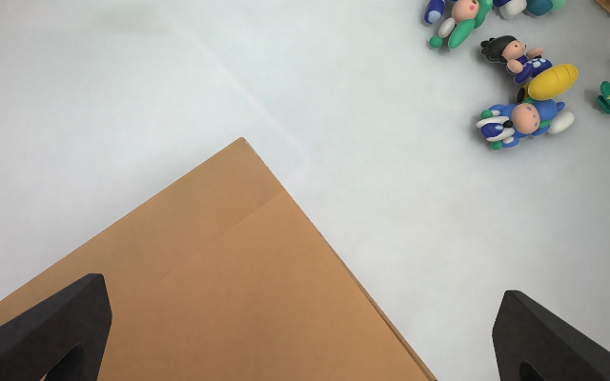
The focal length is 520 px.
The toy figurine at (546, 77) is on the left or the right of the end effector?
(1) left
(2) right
2
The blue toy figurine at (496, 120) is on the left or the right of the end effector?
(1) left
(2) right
2
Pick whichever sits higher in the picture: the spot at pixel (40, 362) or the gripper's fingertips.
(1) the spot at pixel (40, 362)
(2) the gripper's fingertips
2
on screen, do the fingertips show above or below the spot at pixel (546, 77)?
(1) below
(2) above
1
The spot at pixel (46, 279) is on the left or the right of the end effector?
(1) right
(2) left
2
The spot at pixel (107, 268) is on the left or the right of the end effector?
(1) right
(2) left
2
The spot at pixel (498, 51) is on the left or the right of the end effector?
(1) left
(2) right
2
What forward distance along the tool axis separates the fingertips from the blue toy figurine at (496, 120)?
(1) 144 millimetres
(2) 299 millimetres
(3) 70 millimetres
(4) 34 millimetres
2
